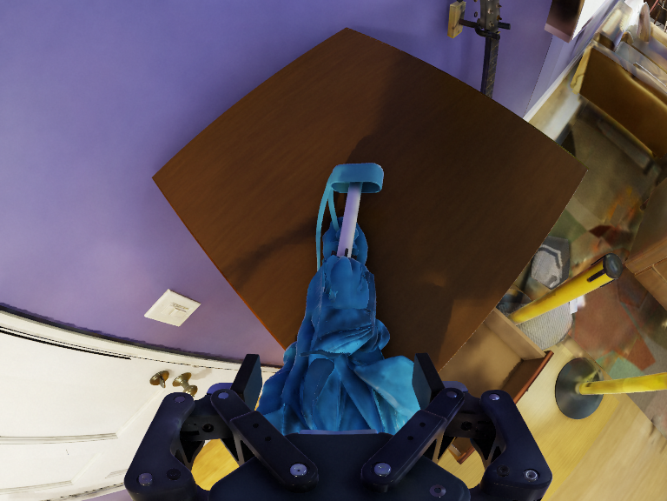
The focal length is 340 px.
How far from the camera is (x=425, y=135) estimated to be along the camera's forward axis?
0.348 meters

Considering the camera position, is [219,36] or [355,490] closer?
[355,490]

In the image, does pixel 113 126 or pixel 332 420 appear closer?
pixel 332 420

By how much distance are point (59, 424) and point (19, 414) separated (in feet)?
0.506

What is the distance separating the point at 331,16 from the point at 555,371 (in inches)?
74.24

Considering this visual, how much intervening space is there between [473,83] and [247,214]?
101.5cm

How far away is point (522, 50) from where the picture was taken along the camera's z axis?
112.0 cm

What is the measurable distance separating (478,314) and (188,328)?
0.676 meters

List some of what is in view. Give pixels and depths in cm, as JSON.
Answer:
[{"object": "dimmer switch", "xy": [168, 298], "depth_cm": 60.6}, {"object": "yellow post", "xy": [595, 277], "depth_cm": 73.4}]

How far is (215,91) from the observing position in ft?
1.314

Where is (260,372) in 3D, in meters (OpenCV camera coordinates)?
(-0.040, 0.067, 0.173)

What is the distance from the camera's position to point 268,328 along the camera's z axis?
0.300 metres

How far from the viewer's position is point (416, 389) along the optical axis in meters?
0.166

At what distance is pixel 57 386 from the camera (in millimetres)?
516

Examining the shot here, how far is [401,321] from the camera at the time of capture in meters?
0.283

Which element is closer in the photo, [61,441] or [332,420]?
[332,420]

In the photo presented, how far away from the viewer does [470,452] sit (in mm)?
640

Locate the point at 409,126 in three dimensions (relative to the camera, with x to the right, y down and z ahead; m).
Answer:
(0.086, -0.140, 0.355)
